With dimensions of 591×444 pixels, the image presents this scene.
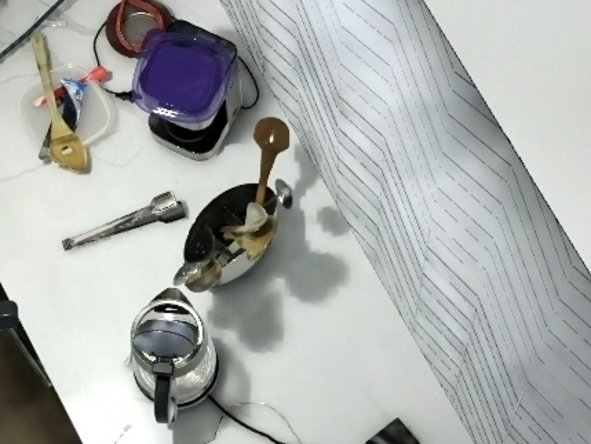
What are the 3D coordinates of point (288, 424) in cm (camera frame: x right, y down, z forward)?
(-1.3, 37.4, 382.6)

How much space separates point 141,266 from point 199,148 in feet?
0.830

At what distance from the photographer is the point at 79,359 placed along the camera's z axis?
152.51 inches

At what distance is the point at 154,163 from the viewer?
3.996 metres

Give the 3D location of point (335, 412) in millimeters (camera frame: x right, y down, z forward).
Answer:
(74, 355, 3834)

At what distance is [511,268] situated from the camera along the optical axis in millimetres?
2880

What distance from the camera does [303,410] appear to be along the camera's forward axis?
3837mm

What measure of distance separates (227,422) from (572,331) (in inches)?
48.26

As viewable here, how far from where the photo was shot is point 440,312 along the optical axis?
3.520 m

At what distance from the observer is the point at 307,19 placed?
3379 mm

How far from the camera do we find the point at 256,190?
386.6cm

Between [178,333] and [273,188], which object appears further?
[273,188]

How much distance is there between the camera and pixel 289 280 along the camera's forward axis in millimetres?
3917

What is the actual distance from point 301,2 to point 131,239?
2.552ft

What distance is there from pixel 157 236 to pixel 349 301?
388mm

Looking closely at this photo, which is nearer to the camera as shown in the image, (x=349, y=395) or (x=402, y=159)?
(x=402, y=159)

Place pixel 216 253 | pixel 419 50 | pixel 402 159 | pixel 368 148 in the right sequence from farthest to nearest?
pixel 216 253, pixel 368 148, pixel 402 159, pixel 419 50

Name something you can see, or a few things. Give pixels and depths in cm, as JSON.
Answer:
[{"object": "wooden utensil", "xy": [58, 135], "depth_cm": 396.0}]
